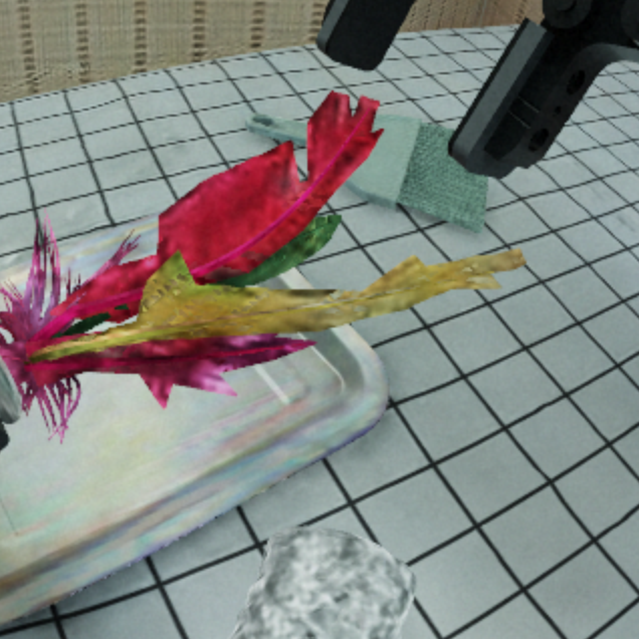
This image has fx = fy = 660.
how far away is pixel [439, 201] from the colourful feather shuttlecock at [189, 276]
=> around 0.287 meters
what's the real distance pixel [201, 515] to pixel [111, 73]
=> around 0.578 meters
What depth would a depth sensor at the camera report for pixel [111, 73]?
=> around 0.685 meters
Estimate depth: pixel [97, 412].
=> around 0.311 meters
